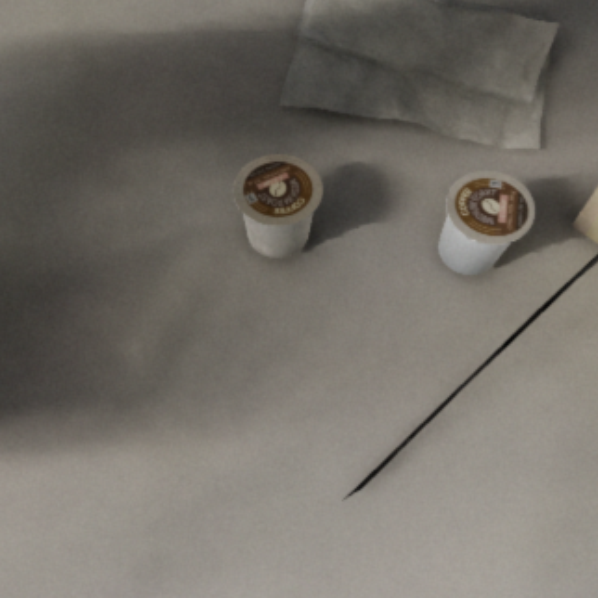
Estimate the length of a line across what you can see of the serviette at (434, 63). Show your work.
True size ≈ 17.9 cm
Opposite edges: (297, 39), (545, 84)
Size in pixels = sqrt((545 - 297)^2 + (84 - 39)^2) = 252 px
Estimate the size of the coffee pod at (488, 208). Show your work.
True size ≈ 6.0 cm
Opposite edges: (440, 257), (517, 180)
Size in pixels = sqrt((517 - 440)^2 + (257 - 180)^2) = 109 px
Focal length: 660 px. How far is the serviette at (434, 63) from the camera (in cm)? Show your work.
Distance = focal length * true size / size in pixels = 660 * 17.9 / 252 = 46.9 cm
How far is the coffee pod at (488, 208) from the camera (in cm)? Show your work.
Distance = focal length * true size / size in pixels = 660 * 6.0 / 109 = 36.3 cm
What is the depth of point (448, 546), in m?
0.316
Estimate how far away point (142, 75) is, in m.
0.481
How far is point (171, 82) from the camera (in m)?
0.476
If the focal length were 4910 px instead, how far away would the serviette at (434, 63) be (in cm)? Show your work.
Distance = focal length * true size / size in pixels = 4910 * 17.9 / 252 = 348.8 cm
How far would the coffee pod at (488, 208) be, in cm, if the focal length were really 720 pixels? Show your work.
Distance = focal length * true size / size in pixels = 720 * 6.0 / 109 = 39.6 cm
